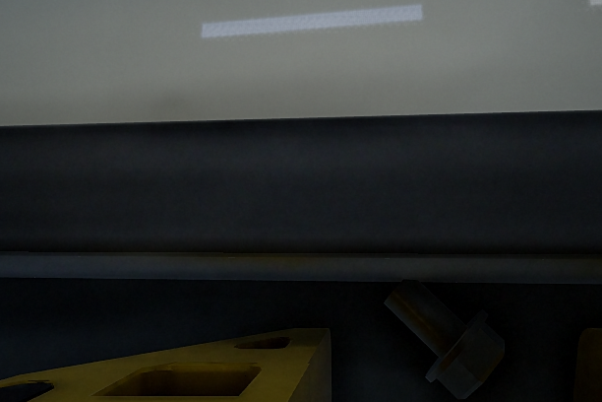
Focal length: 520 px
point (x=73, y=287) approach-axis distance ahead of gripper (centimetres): 2.0
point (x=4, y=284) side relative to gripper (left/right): left
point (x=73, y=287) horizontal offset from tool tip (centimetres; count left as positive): 6.3
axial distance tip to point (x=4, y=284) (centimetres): 2.2
